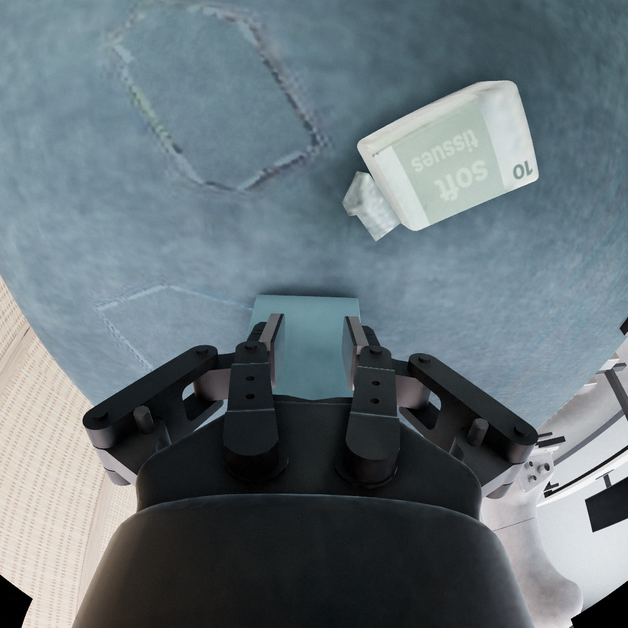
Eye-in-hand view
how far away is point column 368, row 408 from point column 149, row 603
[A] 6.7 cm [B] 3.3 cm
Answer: A
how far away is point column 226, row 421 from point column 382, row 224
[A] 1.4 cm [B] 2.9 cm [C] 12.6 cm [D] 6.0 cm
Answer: C
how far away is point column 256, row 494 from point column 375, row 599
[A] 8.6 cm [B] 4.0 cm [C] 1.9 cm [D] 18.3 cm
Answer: C
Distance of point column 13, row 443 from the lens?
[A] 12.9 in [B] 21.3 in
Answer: B
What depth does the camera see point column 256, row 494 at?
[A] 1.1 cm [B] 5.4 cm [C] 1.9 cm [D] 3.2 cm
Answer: D
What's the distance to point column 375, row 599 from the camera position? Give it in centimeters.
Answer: 1.8 cm
